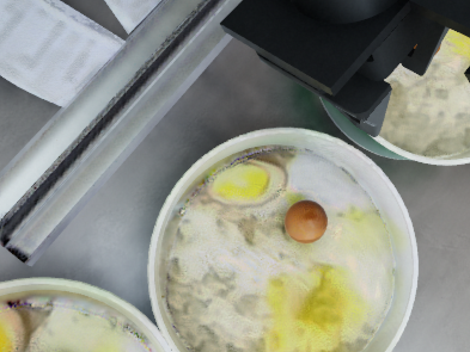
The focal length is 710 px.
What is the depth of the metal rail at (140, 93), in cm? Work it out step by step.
Physical size ≈ 5.1 cm
Opposite edges: (107, 62), (164, 115)
Size in the image = √((164 − 107)² + (115 − 62)²) = 78 px
Depth = focal length × physical size ÷ size in the image = 710 × 5.1 ÷ 78 = 46.4 cm
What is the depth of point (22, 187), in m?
0.438
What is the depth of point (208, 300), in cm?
42.1
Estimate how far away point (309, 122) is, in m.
0.508
